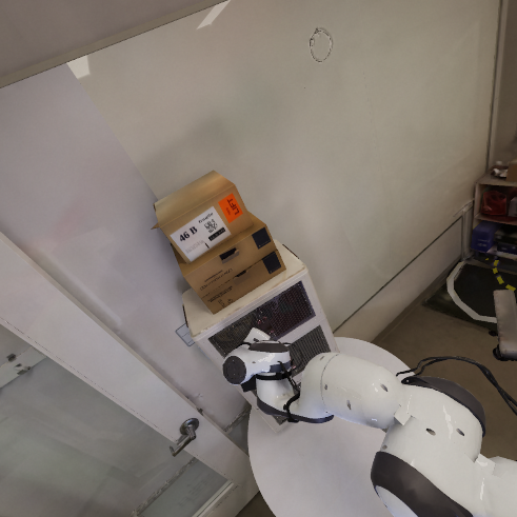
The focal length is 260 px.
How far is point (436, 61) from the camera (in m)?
1.491
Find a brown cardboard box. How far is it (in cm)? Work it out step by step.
Location: (219, 302)
Edge pixels: (207, 306), (282, 258)
Size in pixels = √((282 - 207)² + (306 - 258)²) = 89 px
Physical size ≈ 31.0 cm
Distance = focal length × physical size / size in pixels = 260 × 31.0 / 89 = 90.6 cm
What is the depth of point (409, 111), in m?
1.509
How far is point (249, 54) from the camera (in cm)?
98.4
